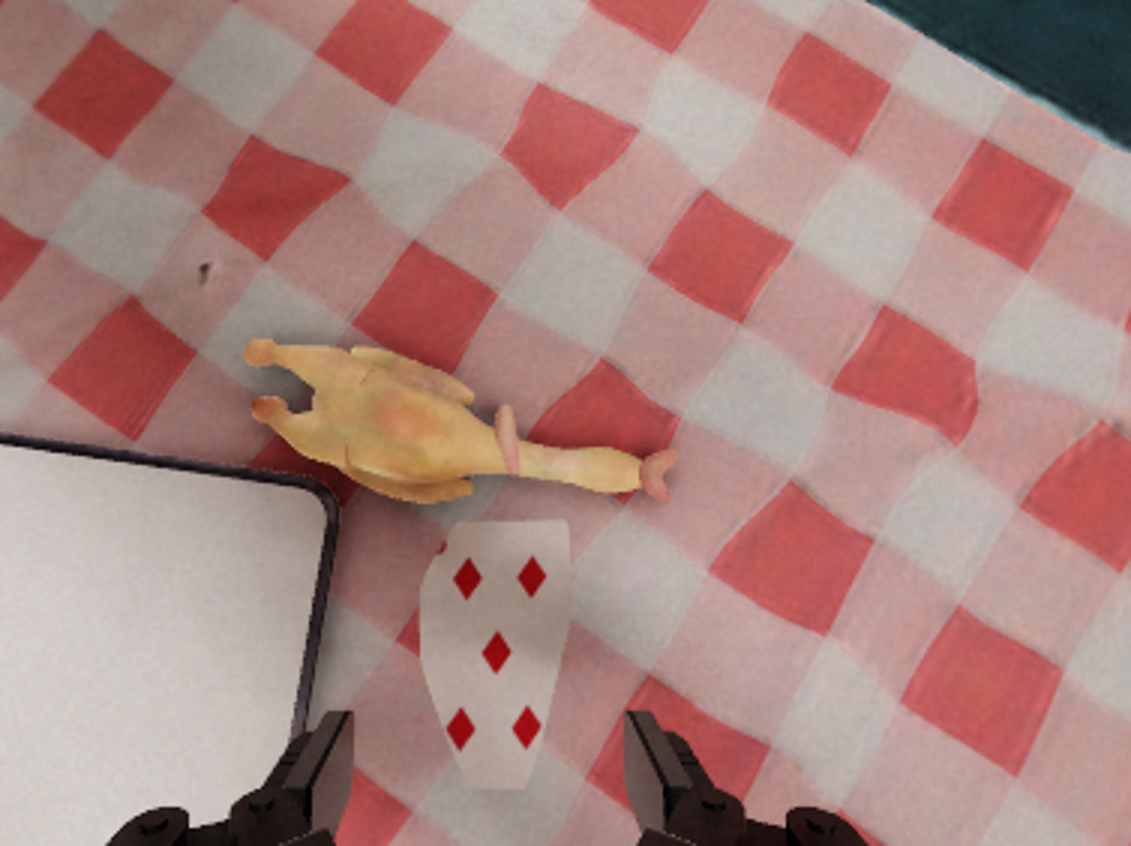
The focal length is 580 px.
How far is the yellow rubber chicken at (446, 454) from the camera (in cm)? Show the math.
Real size ≈ 4.0 cm
Edge pixels: (429, 503), (469, 390)
Size in pixels = √((469 − 429)² + (503 − 390)²) = 120 px
Distance from the camera = focal length × real size / size in pixels = 580 × 4.0 / 120 = 19.3 cm
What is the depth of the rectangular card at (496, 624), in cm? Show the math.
Real size ≈ 8.9 cm
Edge pixels: (496, 522), (496, 789)
Size in pixels = 789 − 522 = 267 px
Distance from the camera = focal length × real size / size in pixels = 580 × 8.9 / 267 = 19.3 cm
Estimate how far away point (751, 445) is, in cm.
21.6
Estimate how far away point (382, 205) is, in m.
0.23
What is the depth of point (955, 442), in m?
0.22
